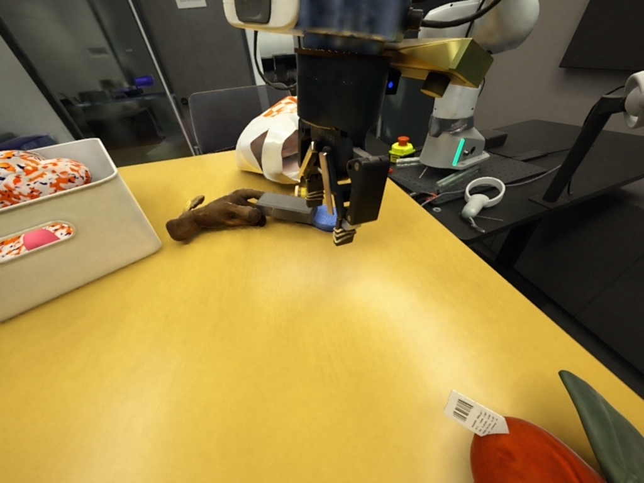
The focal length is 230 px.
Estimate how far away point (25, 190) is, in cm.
46.9
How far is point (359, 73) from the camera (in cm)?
16.4
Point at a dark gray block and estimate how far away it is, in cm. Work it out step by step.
Pixel: (283, 206)
Endpoints: (257, 201), (316, 212)
Size in the image = sqrt((316 - 257)^2 + (212 - 201)^2) = 60 px
Physical size ≈ 12.9 cm
Distance from the camera = focal length * physical size / size in the image = 230 * 12.9 / 60 = 49.5 cm
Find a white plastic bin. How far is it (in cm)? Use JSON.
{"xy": [122, 239], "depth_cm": 42.4}
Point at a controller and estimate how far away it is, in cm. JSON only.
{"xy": [475, 206], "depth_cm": 60.5}
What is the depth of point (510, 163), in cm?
83.0
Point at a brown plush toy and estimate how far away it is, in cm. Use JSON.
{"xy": [234, 215], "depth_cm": 51.2}
